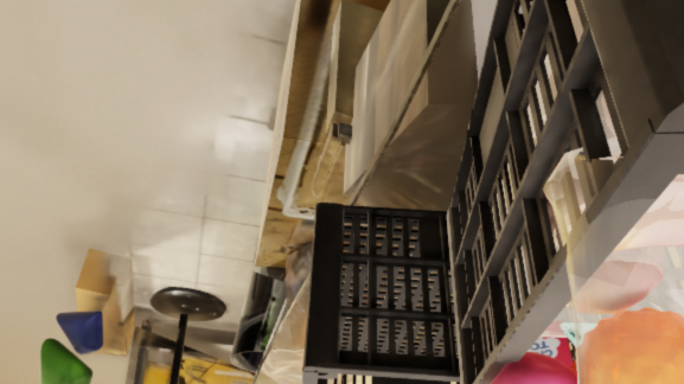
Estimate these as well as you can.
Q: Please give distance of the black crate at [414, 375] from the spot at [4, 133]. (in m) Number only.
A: 1.642
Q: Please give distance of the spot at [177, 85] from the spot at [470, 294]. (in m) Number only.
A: 1.219
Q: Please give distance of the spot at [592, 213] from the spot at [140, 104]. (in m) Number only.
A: 1.463
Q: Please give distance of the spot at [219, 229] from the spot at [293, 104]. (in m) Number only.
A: 1.302
